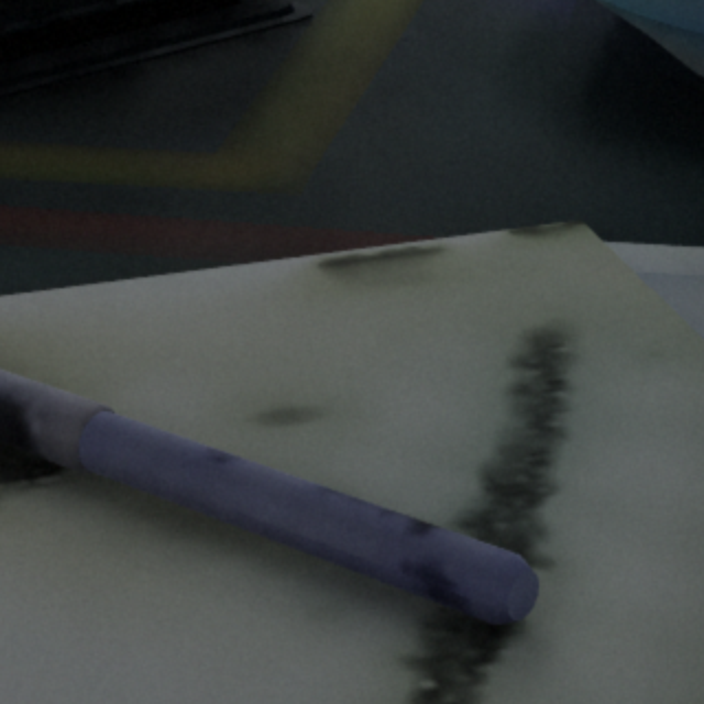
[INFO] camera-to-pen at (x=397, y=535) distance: 33.1 cm
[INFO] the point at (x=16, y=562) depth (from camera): 34.6 cm
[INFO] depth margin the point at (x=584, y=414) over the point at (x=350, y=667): 6.3 cm
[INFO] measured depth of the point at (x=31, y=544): 35.0 cm
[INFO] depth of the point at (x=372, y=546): 33.2 cm
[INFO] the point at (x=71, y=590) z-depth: 33.8 cm
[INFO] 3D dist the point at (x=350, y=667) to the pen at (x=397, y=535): 2.0 cm
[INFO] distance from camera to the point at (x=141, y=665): 32.0 cm
